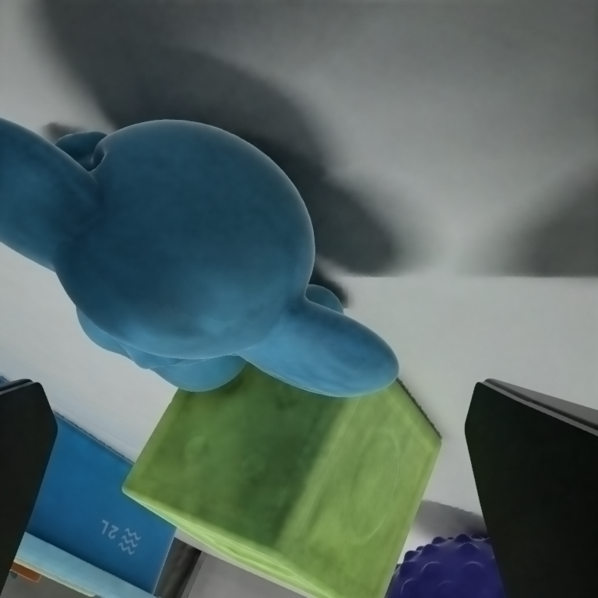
<question>What's the depth of the blue toy @ (x=233, y=247) in this frame?
[A] 1.8 inches
[B] 0.9 inches
[C] 7.4 inches
[D] 3.6 inches</question>
<answer>D</answer>
<question>How far back from the lens is the surface at (x=255, y=407)?
[A] 6.7 inches
[B] 12.4 inches</question>
<answer>A</answer>
<question>Tell me the distance from the viewpoint to the surface at (x=507, y=310).
[A] 10.0 inches
[B] 5.0 inches
[C] 39.7 inches
[D] 19.9 inches</question>
<answer>B</answer>
<question>Report the point-to-point distance between the surface at (x=222, y=279) and the blue toy @ (x=233, y=247).</question>
<answer>0.2 inches.</answer>
<question>The surface at (x=473, y=556) nearer to the lens than the surface at (x=378, y=392)?
[A] Yes
[B] No</question>
<answer>B</answer>
<question>Not the pixel distance, the real one: how far is the surface at (x=473, y=556) from the surface at (x=255, y=407)?
[A] 7.7 inches
[B] 11.4 inches
[C] 17.1 inches
[D] 5.1 inches</question>
<answer>D</answer>
